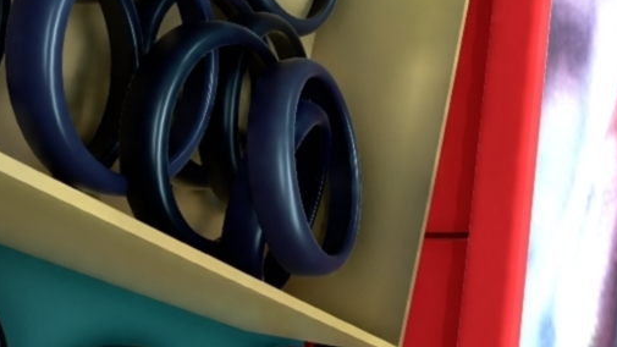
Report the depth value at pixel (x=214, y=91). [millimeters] Roughly 247 mm from the viewpoint.
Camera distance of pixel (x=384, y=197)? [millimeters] Depth: 297 mm.
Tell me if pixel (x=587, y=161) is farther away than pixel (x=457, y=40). yes
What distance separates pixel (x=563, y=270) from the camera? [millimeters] 383 mm.
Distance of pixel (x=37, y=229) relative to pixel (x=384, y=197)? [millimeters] 157 mm or so.
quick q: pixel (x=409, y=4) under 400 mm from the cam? yes
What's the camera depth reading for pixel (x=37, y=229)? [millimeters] Looks like 174 mm.
